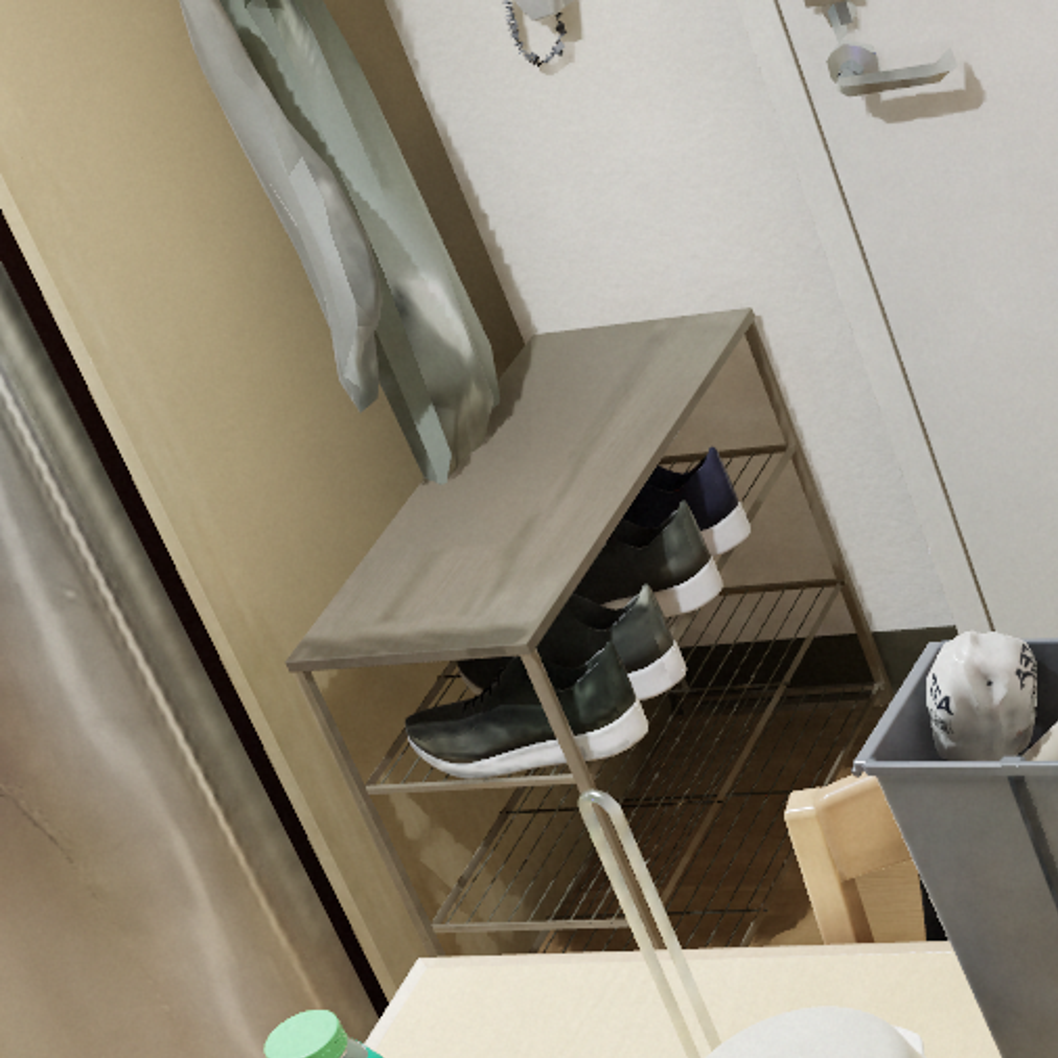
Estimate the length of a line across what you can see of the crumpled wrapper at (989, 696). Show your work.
Actual span ≈ 7.4 cm
Opposite edges: (926, 696), (1036, 696)
Span in the image = 1036 - 926 = 110 px
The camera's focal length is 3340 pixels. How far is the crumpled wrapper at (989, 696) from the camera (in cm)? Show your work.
Distance = focal length × actual span / span in the image = 3340 × 7.4 / 110 = 224.7 cm
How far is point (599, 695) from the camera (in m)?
3.683
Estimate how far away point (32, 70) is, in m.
3.447
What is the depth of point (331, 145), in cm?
380.6
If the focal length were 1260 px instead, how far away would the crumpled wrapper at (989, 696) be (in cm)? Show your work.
Distance = focal length × actual span / span in the image = 1260 × 7.4 / 110 = 84.8 cm
